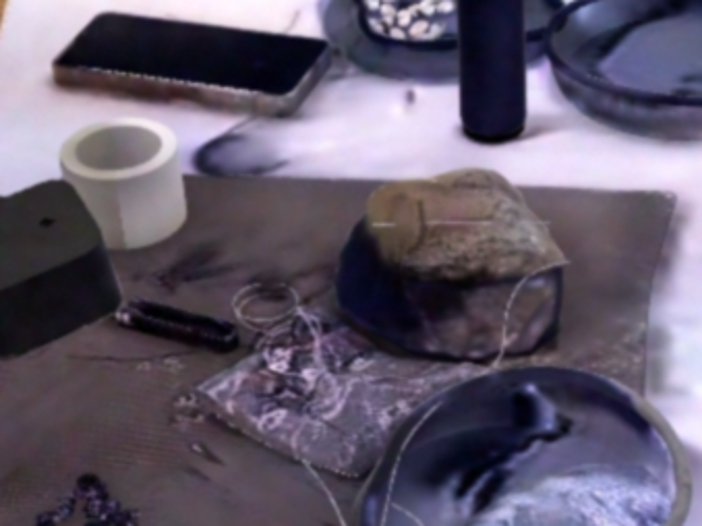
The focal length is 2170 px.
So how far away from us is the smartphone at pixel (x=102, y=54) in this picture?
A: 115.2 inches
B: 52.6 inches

B

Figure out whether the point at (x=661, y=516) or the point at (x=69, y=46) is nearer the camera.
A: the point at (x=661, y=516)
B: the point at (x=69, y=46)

A

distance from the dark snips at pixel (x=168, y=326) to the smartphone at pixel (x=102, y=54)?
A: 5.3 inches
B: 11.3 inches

B

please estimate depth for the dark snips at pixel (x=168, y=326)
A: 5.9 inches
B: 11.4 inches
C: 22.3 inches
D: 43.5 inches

D

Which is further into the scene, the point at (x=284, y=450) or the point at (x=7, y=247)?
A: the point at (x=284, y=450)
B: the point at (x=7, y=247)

A

